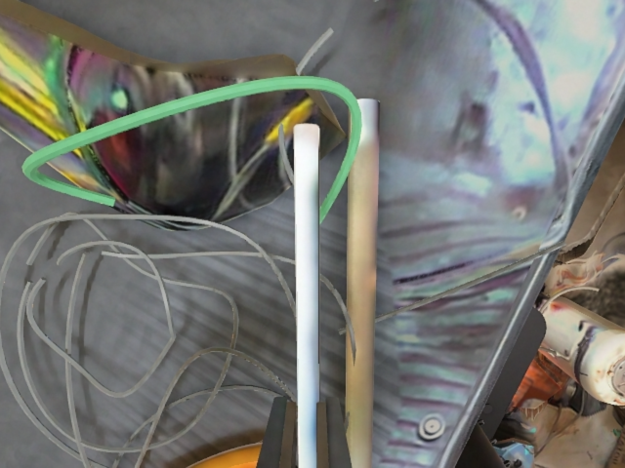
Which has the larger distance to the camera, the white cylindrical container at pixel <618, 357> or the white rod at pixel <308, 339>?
the white cylindrical container

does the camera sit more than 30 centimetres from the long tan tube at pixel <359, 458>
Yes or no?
no

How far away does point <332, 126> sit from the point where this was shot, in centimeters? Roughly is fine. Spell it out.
fifteen centimetres

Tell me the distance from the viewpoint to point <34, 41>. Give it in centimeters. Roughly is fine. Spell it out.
fourteen centimetres

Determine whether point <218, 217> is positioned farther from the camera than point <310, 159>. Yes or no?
yes

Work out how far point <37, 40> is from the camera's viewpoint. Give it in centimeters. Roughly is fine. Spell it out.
fourteen centimetres

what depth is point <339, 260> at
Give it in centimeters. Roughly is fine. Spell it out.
eighteen centimetres

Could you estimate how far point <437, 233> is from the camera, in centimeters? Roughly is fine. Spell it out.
eighteen centimetres

